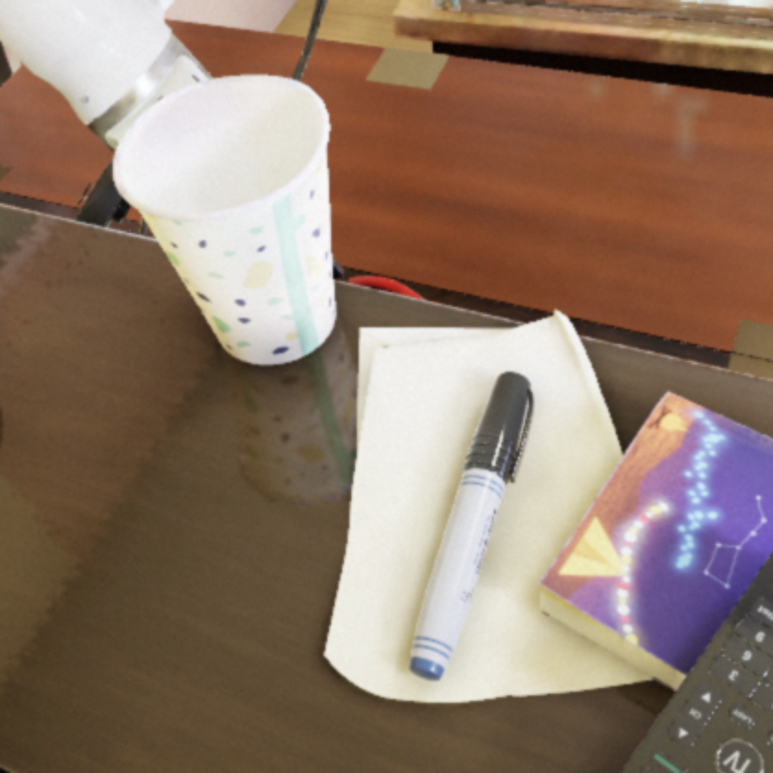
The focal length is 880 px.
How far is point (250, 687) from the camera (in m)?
0.341
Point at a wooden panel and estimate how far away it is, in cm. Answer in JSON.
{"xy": [453, 163], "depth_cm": 87.1}
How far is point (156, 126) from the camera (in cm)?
37.5
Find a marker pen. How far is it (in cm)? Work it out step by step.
Pixel: (455, 577)
Edge pixels: (423, 678), (486, 469)
Span in the image = sqrt((486 - 423)**2 + (678 - 469)**2) = 218 px
Real span ~ 8.7 cm
Depth = focal length * real span / span in the image = 880 * 8.7 / 218 = 35.1 cm
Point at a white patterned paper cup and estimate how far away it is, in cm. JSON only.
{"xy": [243, 246], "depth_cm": 35.0}
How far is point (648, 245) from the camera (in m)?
0.778
